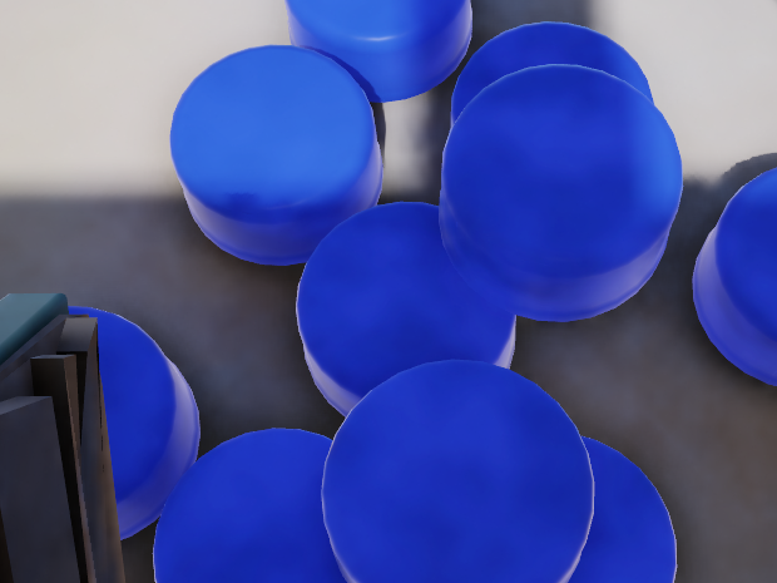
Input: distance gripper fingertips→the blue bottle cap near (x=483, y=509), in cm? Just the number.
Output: 3
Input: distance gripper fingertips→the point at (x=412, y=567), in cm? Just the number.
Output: 3
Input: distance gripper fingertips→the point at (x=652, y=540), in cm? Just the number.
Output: 5
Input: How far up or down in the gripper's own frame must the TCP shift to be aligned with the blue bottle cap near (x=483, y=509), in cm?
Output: 2 down
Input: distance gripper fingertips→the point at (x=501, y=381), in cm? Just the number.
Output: 3
